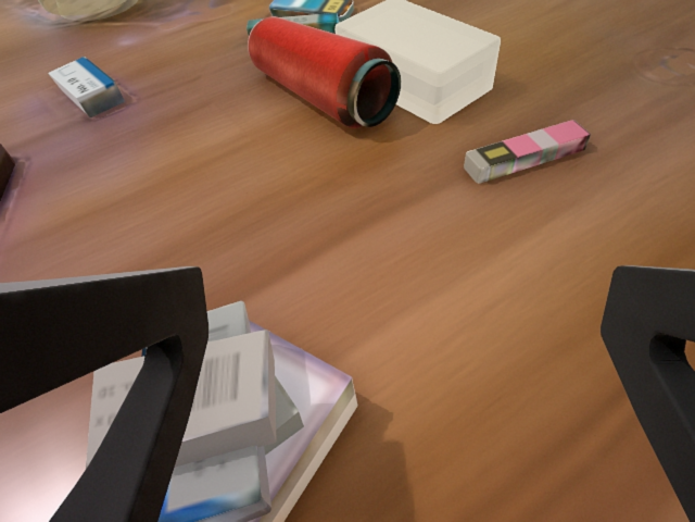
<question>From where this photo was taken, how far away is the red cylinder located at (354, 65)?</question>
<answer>12 in.</answer>
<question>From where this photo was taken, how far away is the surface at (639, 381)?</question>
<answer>3 in.</answer>
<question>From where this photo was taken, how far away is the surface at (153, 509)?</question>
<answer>3 in.</answer>
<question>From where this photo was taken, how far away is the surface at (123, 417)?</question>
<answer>3 in.</answer>
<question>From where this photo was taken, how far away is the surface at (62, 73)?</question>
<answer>15 in.</answer>
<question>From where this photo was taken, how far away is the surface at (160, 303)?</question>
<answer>3 in.</answer>
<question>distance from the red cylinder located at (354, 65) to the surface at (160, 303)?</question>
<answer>10 in.</answer>
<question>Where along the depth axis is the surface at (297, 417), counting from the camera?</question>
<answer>7 in.</answer>
